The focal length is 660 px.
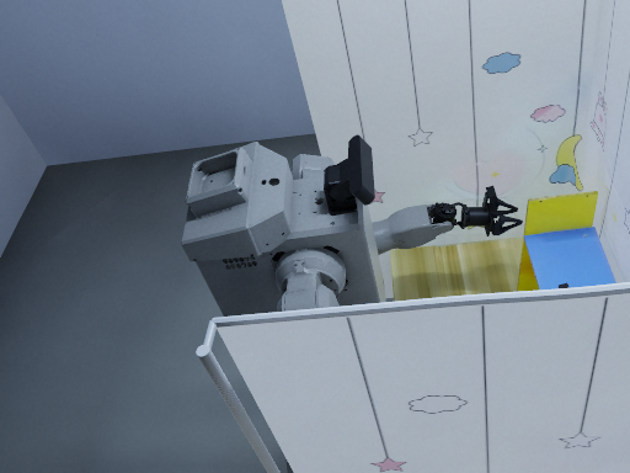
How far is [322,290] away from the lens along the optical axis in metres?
1.371

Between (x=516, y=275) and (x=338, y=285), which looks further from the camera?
(x=516, y=275)

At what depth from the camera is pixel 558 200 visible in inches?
74.72

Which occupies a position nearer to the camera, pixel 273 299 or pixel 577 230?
pixel 273 299

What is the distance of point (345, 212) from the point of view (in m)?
1.407

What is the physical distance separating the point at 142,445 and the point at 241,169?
202.7 centimetres

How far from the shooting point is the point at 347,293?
1.541m

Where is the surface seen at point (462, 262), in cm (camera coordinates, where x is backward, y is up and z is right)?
(-233.8, -9.3, 51.8)

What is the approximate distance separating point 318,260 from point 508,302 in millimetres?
516

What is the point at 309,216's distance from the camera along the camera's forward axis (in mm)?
1429

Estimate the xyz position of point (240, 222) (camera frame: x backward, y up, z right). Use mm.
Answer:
(-1336, 28, -150)

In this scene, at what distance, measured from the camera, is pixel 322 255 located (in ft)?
4.664

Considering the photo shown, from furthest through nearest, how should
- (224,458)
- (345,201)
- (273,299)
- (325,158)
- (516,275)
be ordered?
1. (224,458)
2. (516,275)
3. (325,158)
4. (273,299)
5. (345,201)

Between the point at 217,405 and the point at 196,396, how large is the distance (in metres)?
0.126

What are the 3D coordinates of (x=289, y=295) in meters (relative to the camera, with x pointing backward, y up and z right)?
(-1.382, -0.122, -0.052)

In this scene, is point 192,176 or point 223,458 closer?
point 192,176

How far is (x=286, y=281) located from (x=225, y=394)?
38.6 centimetres

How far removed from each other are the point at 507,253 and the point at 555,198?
463 mm

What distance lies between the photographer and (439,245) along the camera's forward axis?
2.409 m

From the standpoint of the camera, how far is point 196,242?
1361 millimetres

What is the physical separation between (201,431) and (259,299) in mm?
1622

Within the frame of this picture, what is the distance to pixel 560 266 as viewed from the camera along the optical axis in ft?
6.226

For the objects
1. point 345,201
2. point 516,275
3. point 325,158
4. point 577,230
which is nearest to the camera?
point 345,201
